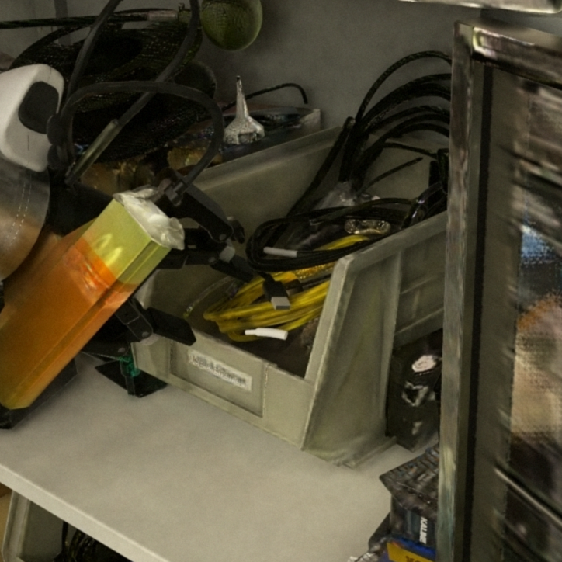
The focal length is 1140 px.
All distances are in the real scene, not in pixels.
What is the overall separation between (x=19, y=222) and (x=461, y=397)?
272 mm

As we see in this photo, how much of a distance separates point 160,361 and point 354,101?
0.33 m

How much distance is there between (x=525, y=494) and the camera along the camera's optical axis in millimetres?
470

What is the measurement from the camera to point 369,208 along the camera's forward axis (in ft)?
3.27

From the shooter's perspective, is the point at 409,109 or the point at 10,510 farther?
the point at 10,510

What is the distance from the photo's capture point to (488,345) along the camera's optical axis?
18.59 inches

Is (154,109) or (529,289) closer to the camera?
(529,289)

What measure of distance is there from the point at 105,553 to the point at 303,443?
0.42 meters

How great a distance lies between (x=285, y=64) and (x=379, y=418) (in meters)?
0.41

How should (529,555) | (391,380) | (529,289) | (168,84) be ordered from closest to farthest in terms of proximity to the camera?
(529,289), (529,555), (168,84), (391,380)

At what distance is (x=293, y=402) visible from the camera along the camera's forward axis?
809 mm

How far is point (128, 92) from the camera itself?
1.01m

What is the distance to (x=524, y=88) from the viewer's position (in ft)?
1.36

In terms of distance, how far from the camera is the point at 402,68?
40.43 inches

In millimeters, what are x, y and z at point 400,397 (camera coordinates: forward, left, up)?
(859, -91, -88)

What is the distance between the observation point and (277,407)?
0.82m

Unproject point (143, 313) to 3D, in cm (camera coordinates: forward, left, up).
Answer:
(77.1, 9.3, -2.2)
